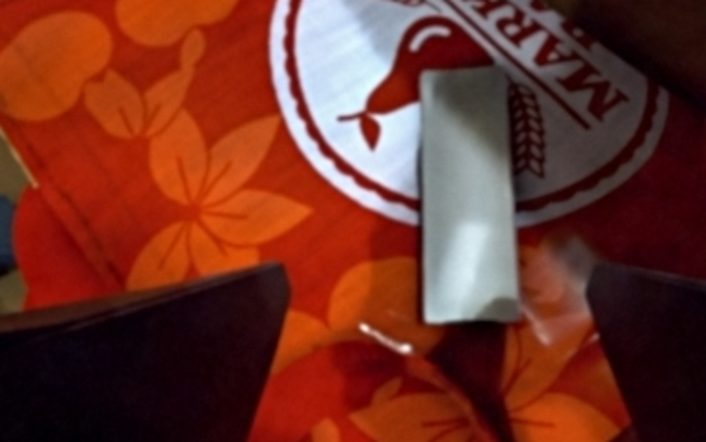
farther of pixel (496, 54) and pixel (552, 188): Pixel (496, 54).
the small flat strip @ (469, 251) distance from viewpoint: 0.145 m.
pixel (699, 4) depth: 0.143 m.
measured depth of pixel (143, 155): 0.182 m.
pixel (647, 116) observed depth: 0.167 m.
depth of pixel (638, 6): 0.169 m.
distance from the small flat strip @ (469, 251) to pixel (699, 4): 0.120 m.
